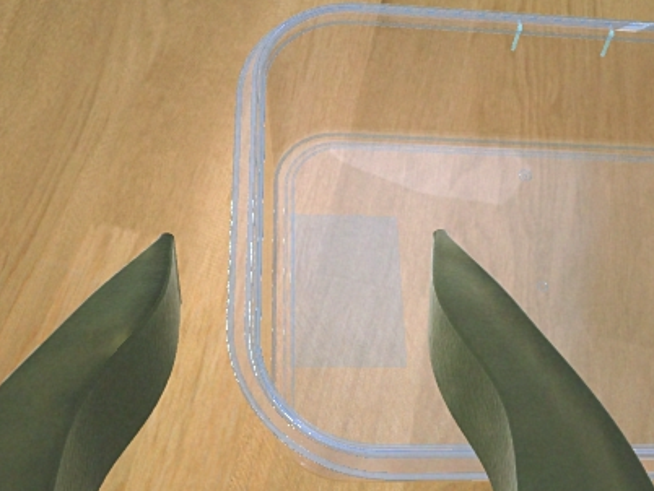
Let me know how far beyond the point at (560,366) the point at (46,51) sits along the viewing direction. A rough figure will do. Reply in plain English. The point at (46,51) sits 11in further back.
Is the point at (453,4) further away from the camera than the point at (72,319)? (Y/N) Y
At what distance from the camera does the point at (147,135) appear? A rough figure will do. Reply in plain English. Maybe 15in.
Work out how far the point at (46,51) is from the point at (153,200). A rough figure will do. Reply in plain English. 4in
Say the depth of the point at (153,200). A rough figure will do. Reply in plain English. The depth is 15in.
